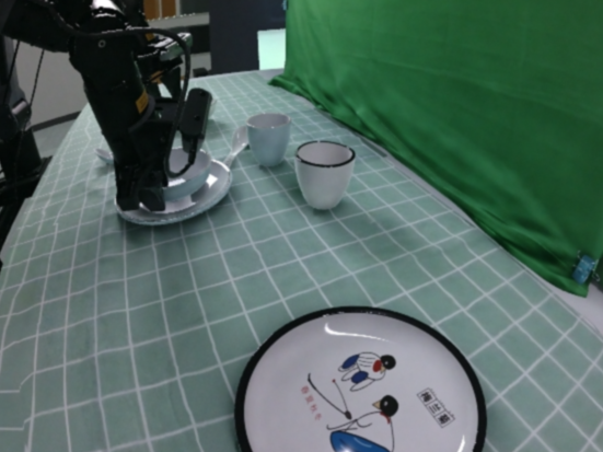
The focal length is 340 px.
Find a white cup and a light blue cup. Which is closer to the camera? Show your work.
White cup: pixel (328, 170), depth ≈ 39.3 cm
Light blue cup: pixel (269, 135), depth ≈ 48.7 cm
Depths: 39.3 < 48.7
Answer: white cup
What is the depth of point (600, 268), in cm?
35.2
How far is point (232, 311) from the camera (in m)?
0.304
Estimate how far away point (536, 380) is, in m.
0.256
